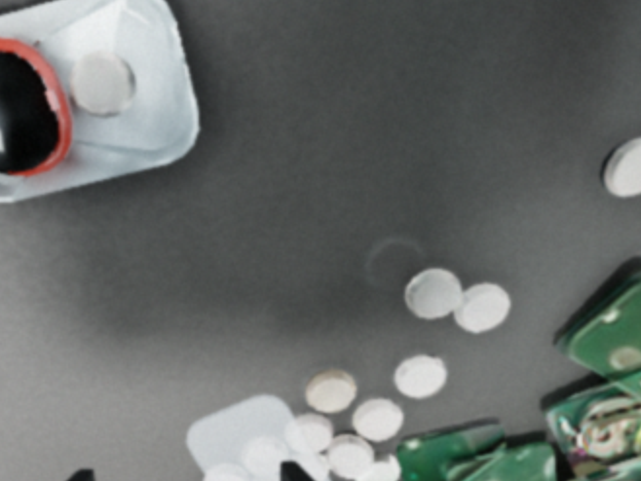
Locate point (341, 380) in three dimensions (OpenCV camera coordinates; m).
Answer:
(0.003, 0.037, 0.152)

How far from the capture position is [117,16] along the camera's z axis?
103 millimetres

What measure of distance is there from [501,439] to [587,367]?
0.100ft

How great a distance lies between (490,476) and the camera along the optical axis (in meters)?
0.174

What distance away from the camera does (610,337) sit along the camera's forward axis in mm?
162

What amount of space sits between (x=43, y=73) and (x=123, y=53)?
17 millimetres

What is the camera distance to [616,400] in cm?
17.0

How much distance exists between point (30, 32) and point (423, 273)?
0.346ft

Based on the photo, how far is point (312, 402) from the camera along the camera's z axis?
0.501ft

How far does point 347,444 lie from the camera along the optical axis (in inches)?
6.34

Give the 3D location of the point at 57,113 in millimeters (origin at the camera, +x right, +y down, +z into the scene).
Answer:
(-54, -26, 104)

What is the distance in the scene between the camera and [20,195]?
10.8cm

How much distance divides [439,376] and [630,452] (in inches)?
2.38

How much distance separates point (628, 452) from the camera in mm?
176

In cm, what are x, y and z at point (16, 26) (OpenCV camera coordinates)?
(-5.9, -4.2, 9.6)

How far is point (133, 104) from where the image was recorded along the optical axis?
0.111m
